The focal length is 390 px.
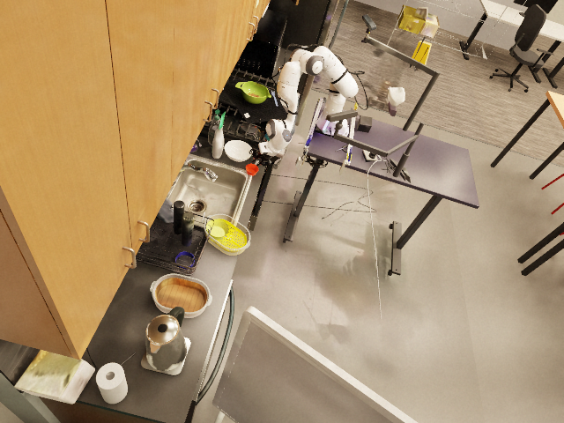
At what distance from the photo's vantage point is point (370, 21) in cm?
241.5

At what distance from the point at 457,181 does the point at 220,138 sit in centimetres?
154.8

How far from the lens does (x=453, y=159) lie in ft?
8.857

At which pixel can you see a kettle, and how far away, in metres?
[167, 336], 1.429 metres

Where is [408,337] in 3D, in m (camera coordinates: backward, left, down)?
(-2.912, -0.945, 0.945)

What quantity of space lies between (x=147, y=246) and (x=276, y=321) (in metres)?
1.215

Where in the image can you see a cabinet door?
(187, 72)

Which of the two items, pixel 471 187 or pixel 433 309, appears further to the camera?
pixel 433 309

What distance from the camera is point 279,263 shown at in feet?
10.093

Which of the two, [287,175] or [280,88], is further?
[287,175]

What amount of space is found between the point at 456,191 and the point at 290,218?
129.9cm

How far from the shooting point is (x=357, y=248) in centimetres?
335.6

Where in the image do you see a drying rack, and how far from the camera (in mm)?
(171, 236), 1970 mm

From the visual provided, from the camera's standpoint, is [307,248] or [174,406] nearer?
[174,406]

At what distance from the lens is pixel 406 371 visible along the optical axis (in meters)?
2.739

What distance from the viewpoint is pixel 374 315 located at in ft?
9.751

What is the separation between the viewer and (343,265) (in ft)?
10.504

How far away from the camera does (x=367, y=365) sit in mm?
2701

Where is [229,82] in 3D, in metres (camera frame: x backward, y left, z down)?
(-2.784, 0.375, -0.922)

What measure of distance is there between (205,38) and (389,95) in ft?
4.014
